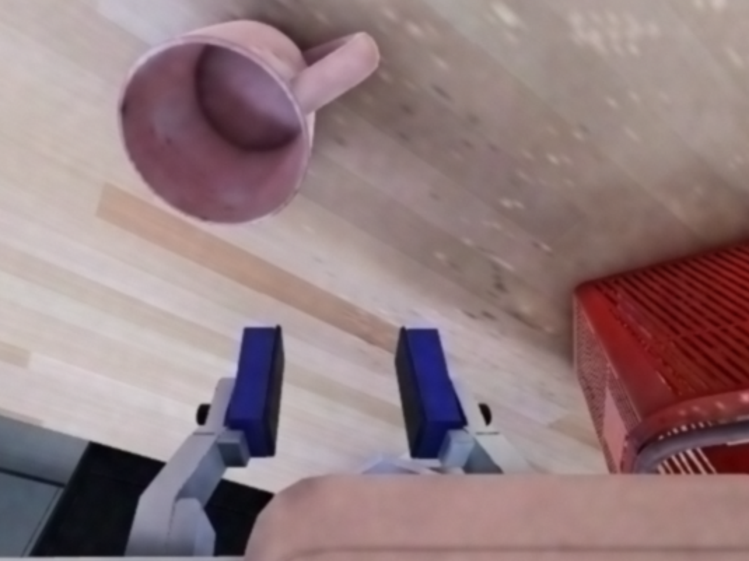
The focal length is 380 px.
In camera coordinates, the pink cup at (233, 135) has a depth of 24.8cm.
